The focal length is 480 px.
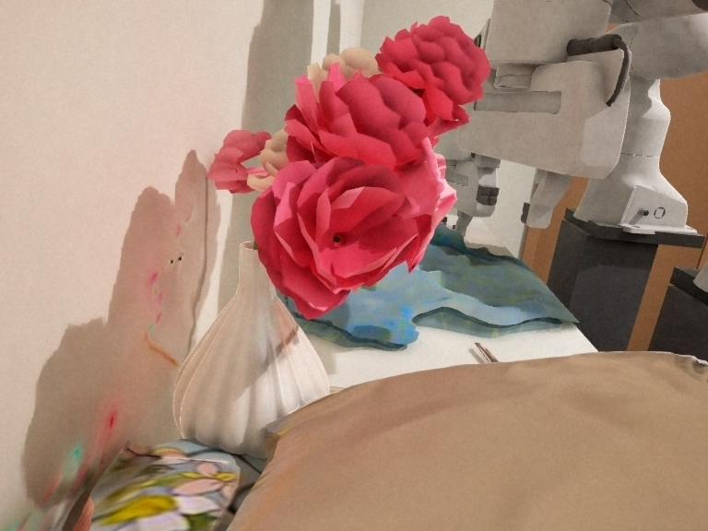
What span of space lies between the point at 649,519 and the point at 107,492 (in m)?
0.181

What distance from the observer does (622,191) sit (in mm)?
919

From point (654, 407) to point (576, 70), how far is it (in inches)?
8.97

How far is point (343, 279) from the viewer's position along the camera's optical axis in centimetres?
16.5

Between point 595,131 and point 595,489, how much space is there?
9.55 inches

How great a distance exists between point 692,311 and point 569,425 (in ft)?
1.867

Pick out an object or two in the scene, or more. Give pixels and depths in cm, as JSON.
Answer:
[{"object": "artificial flowers", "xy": [376, 191], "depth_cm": 15.3}, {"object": "white ribbed vase", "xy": [257, 340], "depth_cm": 23.5}]

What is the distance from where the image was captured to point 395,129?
0.619 ft

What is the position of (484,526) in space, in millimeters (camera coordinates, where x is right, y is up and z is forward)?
(38, -75, 138)

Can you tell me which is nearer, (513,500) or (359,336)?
(513,500)

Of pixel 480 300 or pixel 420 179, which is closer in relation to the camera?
pixel 420 179

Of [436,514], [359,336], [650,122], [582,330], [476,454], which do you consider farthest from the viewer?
[582,330]

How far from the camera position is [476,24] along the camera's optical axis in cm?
207.9

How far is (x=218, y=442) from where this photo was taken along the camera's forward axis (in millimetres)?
230

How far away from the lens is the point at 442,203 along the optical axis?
0.605ft

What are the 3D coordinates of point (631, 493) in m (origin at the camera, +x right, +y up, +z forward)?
(0.085, -0.070, 0.147)

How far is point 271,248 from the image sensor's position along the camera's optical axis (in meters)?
0.156
